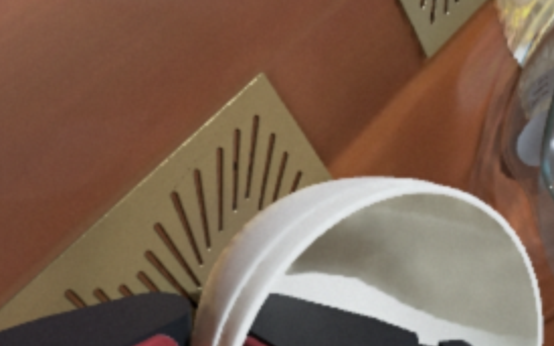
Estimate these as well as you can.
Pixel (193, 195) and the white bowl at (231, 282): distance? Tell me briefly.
They're about 14.0 cm apart.
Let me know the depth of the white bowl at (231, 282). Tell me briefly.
About 15.4 cm.
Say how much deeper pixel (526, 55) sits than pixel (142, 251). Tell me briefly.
Approximately 15.6 cm.
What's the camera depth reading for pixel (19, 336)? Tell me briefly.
It's 15.3 cm away.
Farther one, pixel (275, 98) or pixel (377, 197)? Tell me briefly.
Pixel (275, 98) sits farther back.
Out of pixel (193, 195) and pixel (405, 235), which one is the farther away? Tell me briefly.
It would be pixel (193, 195).
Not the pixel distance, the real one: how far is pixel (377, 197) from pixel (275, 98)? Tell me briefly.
Roughly 16.6 cm.
